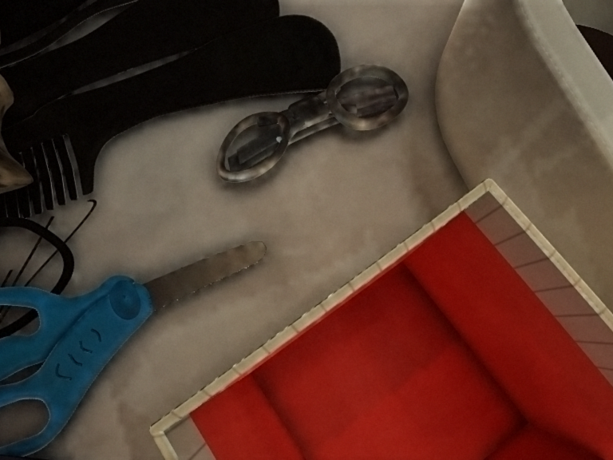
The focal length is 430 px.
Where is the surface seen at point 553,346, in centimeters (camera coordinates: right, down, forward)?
(5.2, 2.5, 9.0)

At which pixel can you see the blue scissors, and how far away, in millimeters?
(119, 305), 152 millimeters

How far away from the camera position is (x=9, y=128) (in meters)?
0.175

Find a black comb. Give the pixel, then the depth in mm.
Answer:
[237,63], 176 mm

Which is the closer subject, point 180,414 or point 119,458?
point 180,414

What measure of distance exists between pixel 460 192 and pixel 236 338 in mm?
101

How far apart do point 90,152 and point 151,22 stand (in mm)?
62

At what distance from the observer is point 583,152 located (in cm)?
9.9

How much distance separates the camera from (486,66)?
0.123 m

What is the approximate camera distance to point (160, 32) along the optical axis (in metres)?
0.181

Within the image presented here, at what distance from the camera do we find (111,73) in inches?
7.08

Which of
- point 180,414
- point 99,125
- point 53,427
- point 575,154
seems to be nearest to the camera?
point 180,414

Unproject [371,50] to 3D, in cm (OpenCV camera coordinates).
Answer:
(2.7, -7.5, 18.0)

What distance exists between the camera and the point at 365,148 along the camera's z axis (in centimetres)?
17.0

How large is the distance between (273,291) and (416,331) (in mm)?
53

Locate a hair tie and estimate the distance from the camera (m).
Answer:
(49, 236), 0.162 m

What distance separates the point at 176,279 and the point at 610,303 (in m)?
0.135

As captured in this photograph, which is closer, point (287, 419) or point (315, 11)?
point (287, 419)

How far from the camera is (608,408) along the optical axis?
0.280 ft

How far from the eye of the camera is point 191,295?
0.526 feet
